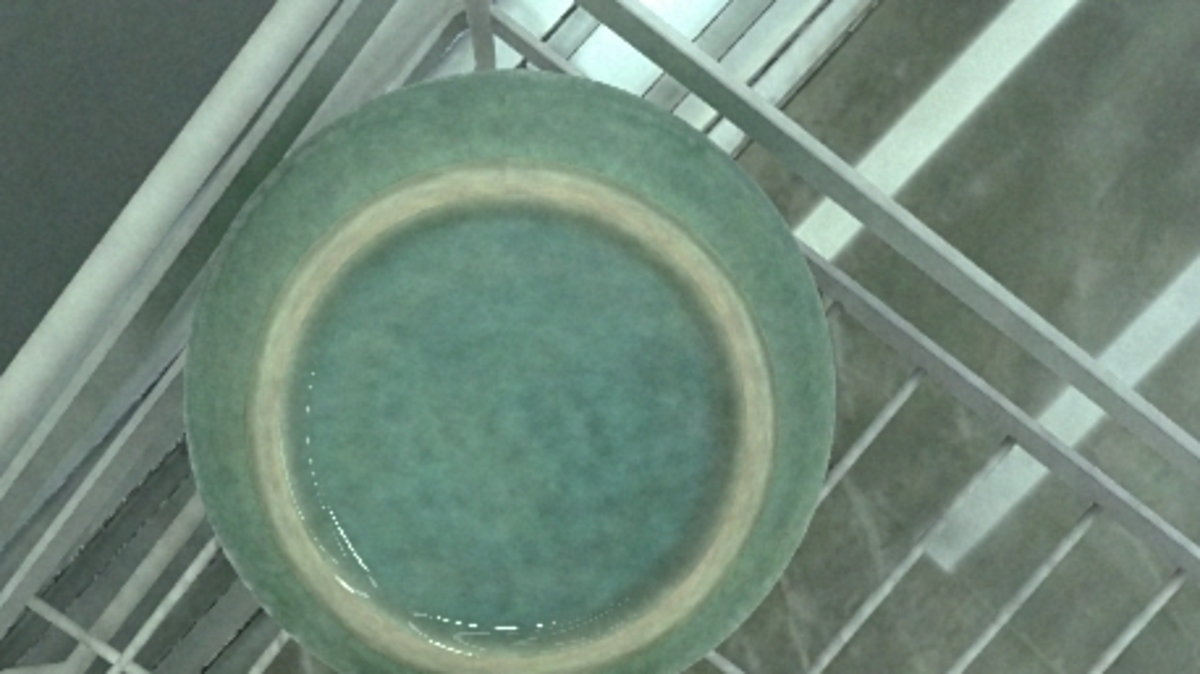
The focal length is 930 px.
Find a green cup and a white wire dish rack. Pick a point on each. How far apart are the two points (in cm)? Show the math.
Green cup: pixel (596, 447), depth ≈ 13.0 cm
White wire dish rack: pixel (11, 402), depth ≈ 11.4 cm
Offset across the image ≈ 7.3 cm
Depth offset = 13.0 - 11.4 = 1.6 cm
Straight-line distance = sqrt(offset across the image^2 + depth offset^2) = sqrt(7.3^2 + 1.6^2) = 7.5 cm
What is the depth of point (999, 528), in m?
0.266
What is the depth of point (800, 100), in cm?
25.2
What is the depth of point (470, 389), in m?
0.129
